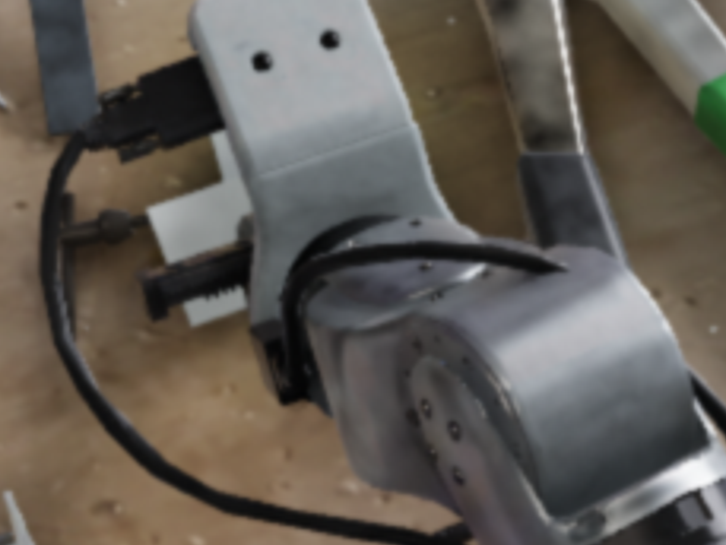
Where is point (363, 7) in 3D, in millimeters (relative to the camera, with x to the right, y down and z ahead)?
(0, -71, 702)

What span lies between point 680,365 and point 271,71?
16.5cm

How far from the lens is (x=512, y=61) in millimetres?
858

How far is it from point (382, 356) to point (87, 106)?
0.933 ft

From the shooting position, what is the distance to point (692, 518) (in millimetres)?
567

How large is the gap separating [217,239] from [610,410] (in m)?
0.284

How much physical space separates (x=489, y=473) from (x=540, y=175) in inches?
10.47

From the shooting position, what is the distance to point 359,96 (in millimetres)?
694

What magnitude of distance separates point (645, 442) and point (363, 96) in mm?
155

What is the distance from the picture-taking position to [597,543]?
1.860ft

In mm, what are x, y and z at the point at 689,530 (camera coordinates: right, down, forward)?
(71, 56, 564)

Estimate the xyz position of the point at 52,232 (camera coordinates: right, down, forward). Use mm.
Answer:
(-81, -10, 687)

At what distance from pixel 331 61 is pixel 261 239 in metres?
0.051

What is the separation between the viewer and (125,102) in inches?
27.49

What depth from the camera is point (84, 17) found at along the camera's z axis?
0.879 m

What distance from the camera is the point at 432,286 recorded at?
0.619 m

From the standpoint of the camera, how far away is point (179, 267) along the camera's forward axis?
722 mm

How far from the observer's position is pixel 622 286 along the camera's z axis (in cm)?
58.4
